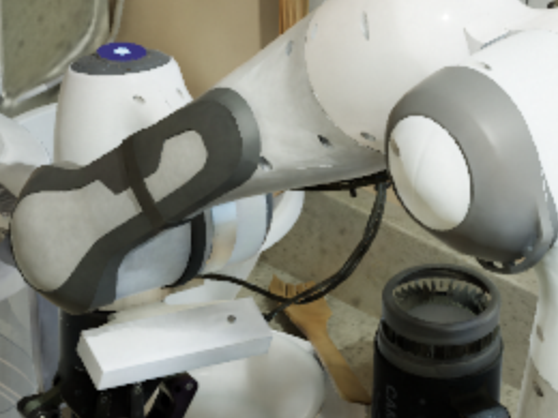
Input: Estimate how far from the lens the spot at (391,228) is. Measure in meters.
Output: approximately 2.70 m
Input: Estimate how far from the lens the spot at (56,204) is. Measure in meters.
Output: approximately 2.07 m
Input: Estimate how far from the lens the black container seen at (428,393) is. Measure in meters.
Output: approximately 2.47 m
Input: Estimate how far from the lens the wooden slotted spoon seen at (331,356) is. Measure in meters.
Output: approximately 2.63 m
